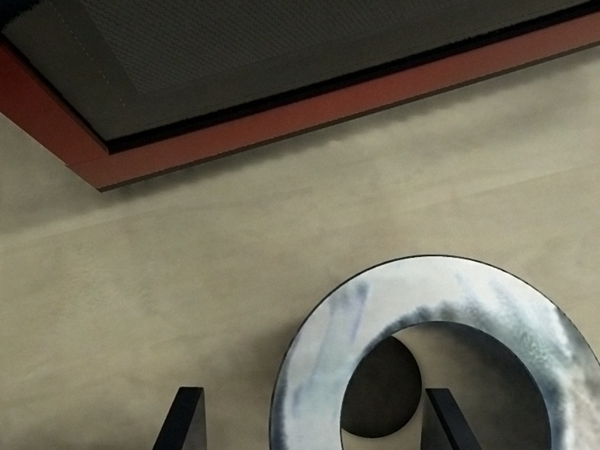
In the photo, pixel (347, 76) is found to the right of the gripper.
Along the gripper's pointing direction, pixel (580, 370) lies ahead of the fingertips by 0.7cm.
In the plane normal to the approach direction, the tool must move to align with pixel (212, 143) by 5.4cm left and 7.3cm up.
Only counting the approach direction, pixel (347, 76) is forward of the fingertip plane by 13.9cm.
Pointing the fingers straight at pixel (580, 370) calls for a shift of 8.2cm right and 0.9cm up.
The camera's distance to pixel (212, 143) comes out to 27.1cm.
The TCP, moving up or down in the tool frame to center on pixel (347, 76), needs to go 10.9cm up.
